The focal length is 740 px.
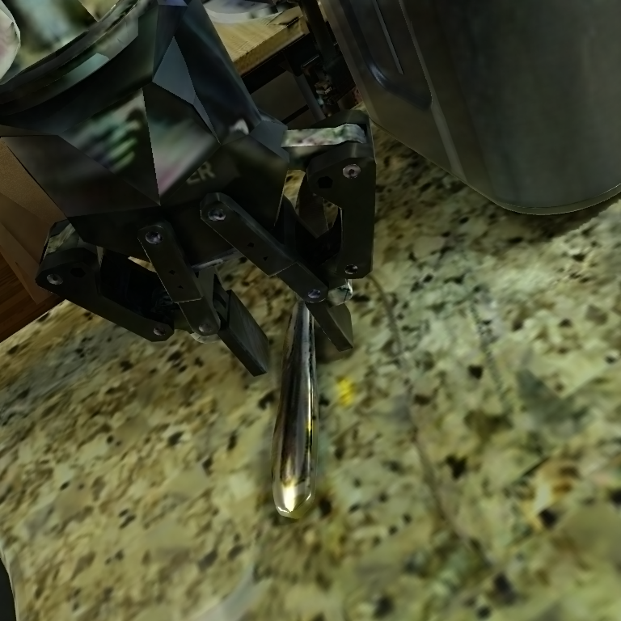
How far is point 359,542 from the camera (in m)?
0.261

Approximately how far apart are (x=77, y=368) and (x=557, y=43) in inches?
11.43

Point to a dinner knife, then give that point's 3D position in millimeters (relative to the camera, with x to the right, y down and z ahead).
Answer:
(290,442), at (-8, 53, 294)

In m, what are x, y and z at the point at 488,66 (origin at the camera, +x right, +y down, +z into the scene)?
(0.065, -0.089, 0.270)

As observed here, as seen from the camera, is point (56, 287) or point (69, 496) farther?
point (69, 496)

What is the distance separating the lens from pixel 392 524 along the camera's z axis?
26.1cm

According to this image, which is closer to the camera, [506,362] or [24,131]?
[24,131]

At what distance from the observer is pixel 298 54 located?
0.816 meters

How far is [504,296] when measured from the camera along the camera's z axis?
311 millimetres

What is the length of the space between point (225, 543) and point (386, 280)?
141 mm

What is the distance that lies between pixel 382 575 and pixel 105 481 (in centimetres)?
14.7

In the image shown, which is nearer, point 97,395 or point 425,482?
point 425,482

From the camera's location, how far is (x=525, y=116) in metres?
0.279

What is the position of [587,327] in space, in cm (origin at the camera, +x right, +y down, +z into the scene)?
(10.7, 0.6, 28.3)

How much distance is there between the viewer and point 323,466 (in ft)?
0.952

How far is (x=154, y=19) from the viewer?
0.626 feet

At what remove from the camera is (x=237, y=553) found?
280 mm

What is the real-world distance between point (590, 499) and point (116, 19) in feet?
0.658
